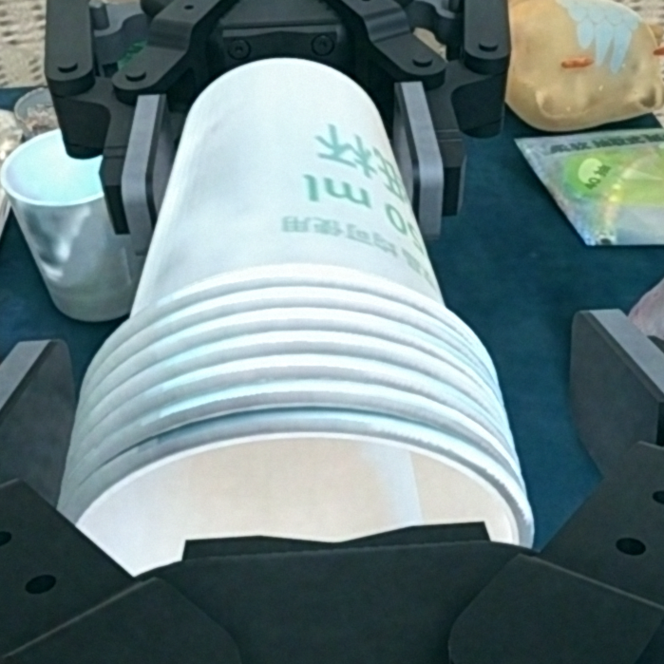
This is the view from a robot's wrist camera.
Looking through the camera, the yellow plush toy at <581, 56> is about 620 millimeters away.
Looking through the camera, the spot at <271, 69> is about 193 millimeters away.
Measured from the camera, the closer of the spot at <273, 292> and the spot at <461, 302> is the spot at <273, 292>.
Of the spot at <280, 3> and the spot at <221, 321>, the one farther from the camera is the spot at <280, 3>.
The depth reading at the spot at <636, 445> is 92 millimeters.
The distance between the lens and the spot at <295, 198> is 153 millimeters.
